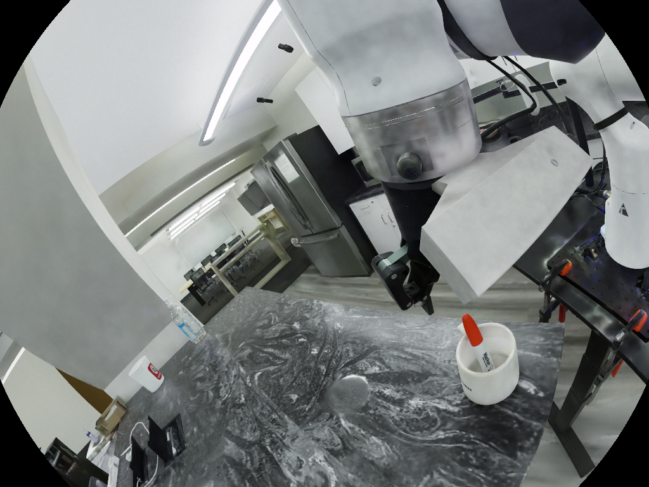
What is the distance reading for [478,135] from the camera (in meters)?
0.116

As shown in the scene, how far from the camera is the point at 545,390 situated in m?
0.206

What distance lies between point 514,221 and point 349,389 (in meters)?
0.495

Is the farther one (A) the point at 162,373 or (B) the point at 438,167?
(A) the point at 162,373

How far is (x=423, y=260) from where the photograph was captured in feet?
0.637

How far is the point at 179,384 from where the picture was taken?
2.786 ft

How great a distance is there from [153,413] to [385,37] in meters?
1.363

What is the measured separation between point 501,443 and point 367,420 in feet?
0.807

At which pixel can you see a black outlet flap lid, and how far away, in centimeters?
[135, 441], 49.0 centimeters

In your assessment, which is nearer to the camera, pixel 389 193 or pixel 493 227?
pixel 493 227

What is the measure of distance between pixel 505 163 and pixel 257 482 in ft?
2.051

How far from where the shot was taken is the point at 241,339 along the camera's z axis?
93.5cm

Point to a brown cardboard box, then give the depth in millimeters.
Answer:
(115, 410), 781 millimeters

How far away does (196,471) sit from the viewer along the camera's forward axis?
37.6 cm

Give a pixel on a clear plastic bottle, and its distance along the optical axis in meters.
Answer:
[188, 330], 1.143 meters

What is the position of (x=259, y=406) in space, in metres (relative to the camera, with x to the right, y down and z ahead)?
(-0.174, 0.437, 0.532)

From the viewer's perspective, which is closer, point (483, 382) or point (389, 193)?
point (389, 193)

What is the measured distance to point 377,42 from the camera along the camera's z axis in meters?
0.083

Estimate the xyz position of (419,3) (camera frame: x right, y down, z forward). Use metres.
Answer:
(0.044, -0.111, 0.066)

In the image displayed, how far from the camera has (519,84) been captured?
118mm

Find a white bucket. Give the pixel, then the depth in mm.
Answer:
[151, 375], 910 mm
